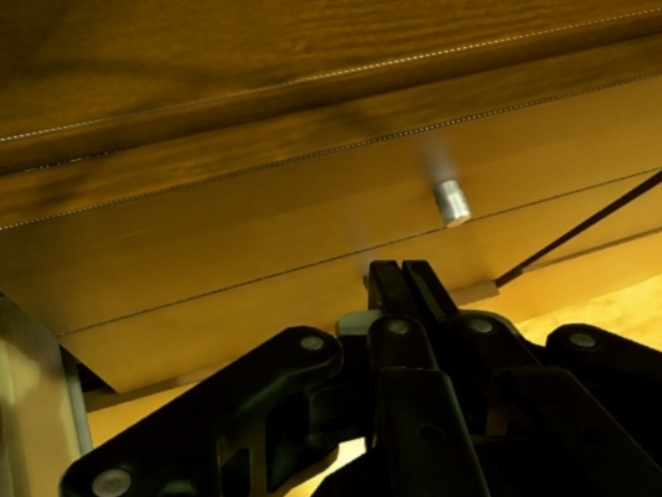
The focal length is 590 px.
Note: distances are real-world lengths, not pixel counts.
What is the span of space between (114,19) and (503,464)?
15.2 centimetres

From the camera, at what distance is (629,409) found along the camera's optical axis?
124 mm

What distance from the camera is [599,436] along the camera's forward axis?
0.288ft

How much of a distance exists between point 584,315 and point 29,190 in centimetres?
141.4

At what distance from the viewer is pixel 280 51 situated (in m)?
0.173

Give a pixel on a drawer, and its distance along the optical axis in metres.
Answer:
(242, 203), 0.195 metres

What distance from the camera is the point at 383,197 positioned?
0.239m

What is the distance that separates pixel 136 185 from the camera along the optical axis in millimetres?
166

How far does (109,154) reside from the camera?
0.167 m

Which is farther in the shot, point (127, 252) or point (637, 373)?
point (127, 252)

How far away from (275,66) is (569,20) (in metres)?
0.100

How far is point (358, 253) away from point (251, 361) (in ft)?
0.657

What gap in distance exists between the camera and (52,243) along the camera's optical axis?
17.2 centimetres

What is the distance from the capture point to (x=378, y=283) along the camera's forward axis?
153mm

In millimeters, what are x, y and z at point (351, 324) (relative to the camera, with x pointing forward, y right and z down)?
(138, 4, 17)

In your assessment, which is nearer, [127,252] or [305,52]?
[305,52]

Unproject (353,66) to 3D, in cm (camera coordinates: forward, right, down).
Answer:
(17.6, 0.7, -5.4)

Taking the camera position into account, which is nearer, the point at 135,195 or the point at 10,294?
the point at 135,195
